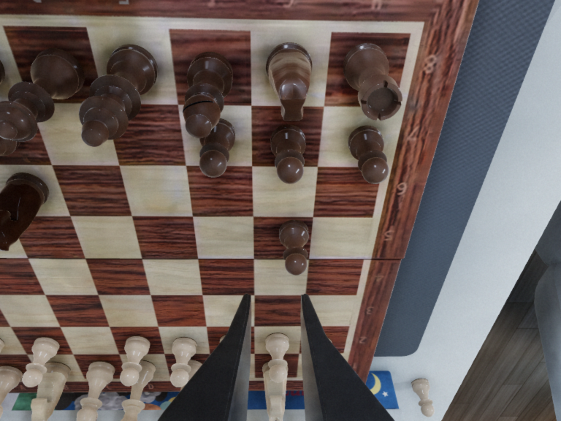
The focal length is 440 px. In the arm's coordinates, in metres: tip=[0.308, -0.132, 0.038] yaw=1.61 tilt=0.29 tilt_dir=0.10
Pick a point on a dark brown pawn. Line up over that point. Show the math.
Dark brown pawn: at (296, 256)
Going straight down, the gripper lands at: (274, 227)
Gap right in the image ≈ 0.010 m
Gap up in the image ≈ 0.004 m
Image right, in the arm's axes = (cos(yaw), sin(yaw)) = (cos(1.61), sin(1.61)) = (-0.039, 0.999)
Image up, in the arm's axes = (-sin(yaw), cos(yaw)) = (-0.999, -0.039)
Move = gap right * image right + gap up * image up = 0.010 * (-0.039, 0.999) + 0.004 * (-0.999, -0.039) = (-0.004, 0.010) m
Target = tip + move = (0.308, -0.132) + (-0.004, 0.010) = (0.304, -0.122) m
Distance to move = sqrt((-0.004)^2 + 0.010^2) = 0.011 m
Lined up before the move (within 0.02 m)? 0.011 < 0.02, so yes
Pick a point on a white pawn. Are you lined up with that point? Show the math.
White pawn: at (181, 343)
Going straight down, the gripper lands at: (274, 227)
Gap right in the image ≈ -0.060 m
Gap up in the image ≈ -0.093 m
Image right, in the arm's axes = (cos(yaw), sin(yaw)) = (cos(1.61), sin(1.61)) = (-0.039, 0.999)
Image up, in the arm's axes = (-sin(yaw), cos(yaw)) = (-0.999, -0.039)
Move = gap right * image right + gap up * image up = -0.060 * (-0.039, 0.999) + (-0.093) * (-0.999, -0.039) = (0.095, -0.056) m
Target = tip + move = (0.308, -0.132) + (0.095, -0.056) = (0.403, -0.188) m
Distance to move = sqrt(0.095^2 + (-0.056)^2) = 0.110 m
Lined up (within 0.02 m)? 0.110 >= 0.02, so no
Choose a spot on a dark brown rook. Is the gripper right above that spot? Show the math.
Dark brown rook: at (361, 62)
Going straight down, the gripper lands at: (274, 227)
Gap right in the image ≈ 0.033 m
Gap up in the image ≈ 0.090 m
Image right, in the arm's axes = (cos(yaw), sin(yaw)) = (cos(1.61), sin(1.61)) = (-0.039, 0.999)
Image up, in the arm's axes = (-sin(yaw), cos(yaw)) = (-0.999, -0.039)
Move = gap right * image right + gap up * image up = 0.033 * (-0.039, 0.999) + 0.090 * (-0.999, -0.039) = (-0.091, 0.029) m
Target = tip + move = (0.308, -0.132) + (-0.091, 0.029) = (0.217, -0.103) m
Distance to move = sqrt((-0.091)^2 + 0.029^2) = 0.096 m
Lined up (within 0.02 m)? 0.096 >= 0.02, so no
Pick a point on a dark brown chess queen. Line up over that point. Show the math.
Dark brown chess queen: at (47, 76)
Going straight down, the gripper lands at: (274, 227)
Gap right in the image ≈ -0.082 m
Gap up in the image ≈ 0.087 m
Image right, in the arm's axes = (cos(yaw), sin(yaw)) = (cos(1.61), sin(1.61)) = (-0.039, 0.999)
Image up, in the arm's axes = (-sin(yaw), cos(yaw)) = (-0.999, -0.039)
Move = gap right * image right + gap up * image up = -0.082 * (-0.039, 0.999) + 0.087 * (-0.999, -0.039) = (-0.084, -0.085) m
Target = tip + move = (0.308, -0.132) + (-0.084, -0.085) = (0.224, -0.217) m
Distance to move = sqrt((-0.084)^2 + (-0.085)^2) = 0.120 m
Lined up before the move (within 0.02 m)? 0.120 >= 0.02, so no
